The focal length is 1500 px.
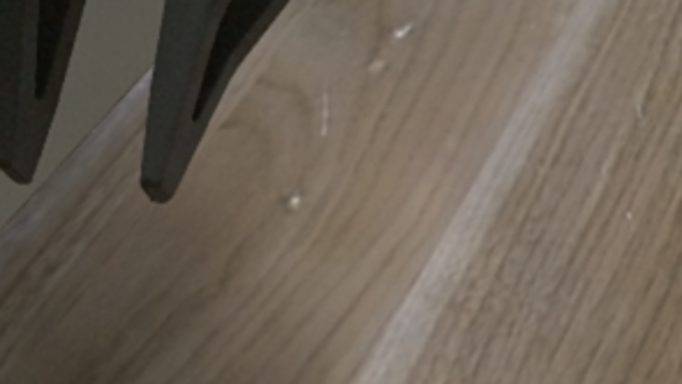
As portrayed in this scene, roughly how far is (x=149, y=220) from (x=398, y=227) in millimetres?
73

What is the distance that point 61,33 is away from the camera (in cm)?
28.9

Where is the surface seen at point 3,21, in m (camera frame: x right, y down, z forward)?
(-0.058, -0.029, 0.264)

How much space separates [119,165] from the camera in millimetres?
447

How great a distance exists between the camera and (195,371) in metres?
0.399

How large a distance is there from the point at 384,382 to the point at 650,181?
0.418 feet

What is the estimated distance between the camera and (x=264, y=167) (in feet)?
1.496

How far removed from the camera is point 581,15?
0.535 meters

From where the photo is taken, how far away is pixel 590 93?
0.505 m

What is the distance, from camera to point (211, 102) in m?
0.284

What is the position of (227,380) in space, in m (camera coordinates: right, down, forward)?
(-0.030, 0.050, 0.398)

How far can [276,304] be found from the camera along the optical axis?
0.419 m

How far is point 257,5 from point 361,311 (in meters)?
0.148

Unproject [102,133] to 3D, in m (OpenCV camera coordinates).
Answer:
(-0.071, -0.018, 0.455)

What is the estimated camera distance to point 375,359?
411 mm

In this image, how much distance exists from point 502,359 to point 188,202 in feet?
0.336

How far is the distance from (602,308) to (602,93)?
3.85 inches
